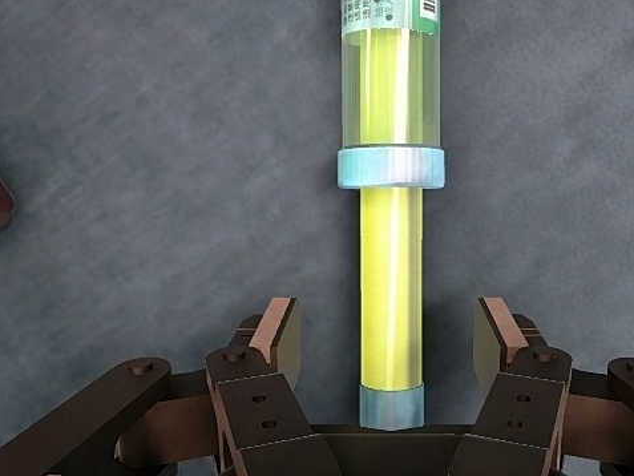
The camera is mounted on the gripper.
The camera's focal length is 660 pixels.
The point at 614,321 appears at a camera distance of 204 mm.
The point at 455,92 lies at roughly 205 mm from the camera.
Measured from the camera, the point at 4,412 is 223 mm away.
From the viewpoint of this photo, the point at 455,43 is 205 mm away.
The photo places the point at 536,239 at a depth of 205 mm.
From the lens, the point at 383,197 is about 185 mm away.
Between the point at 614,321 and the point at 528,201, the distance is 47 mm.
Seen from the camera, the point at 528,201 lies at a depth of 205 mm.
